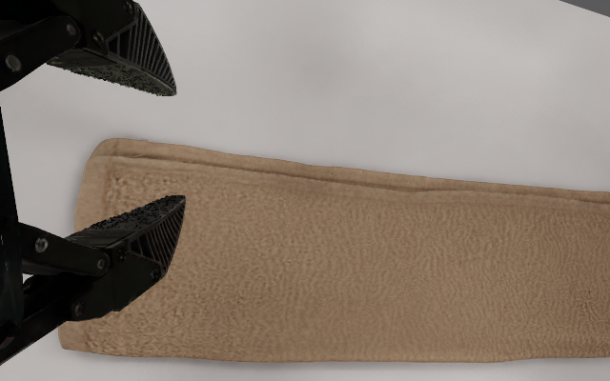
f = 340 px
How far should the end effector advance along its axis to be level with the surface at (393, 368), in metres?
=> 0.095
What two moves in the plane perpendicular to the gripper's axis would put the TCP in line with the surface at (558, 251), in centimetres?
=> 31.4 to the right, 10.9 down
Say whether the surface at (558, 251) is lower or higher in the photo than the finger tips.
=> lower
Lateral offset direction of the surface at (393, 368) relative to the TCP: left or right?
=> right
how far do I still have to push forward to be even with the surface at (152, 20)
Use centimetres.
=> 11.2
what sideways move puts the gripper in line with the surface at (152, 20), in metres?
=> 0.071 to the left
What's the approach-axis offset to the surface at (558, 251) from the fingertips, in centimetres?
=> 16.4
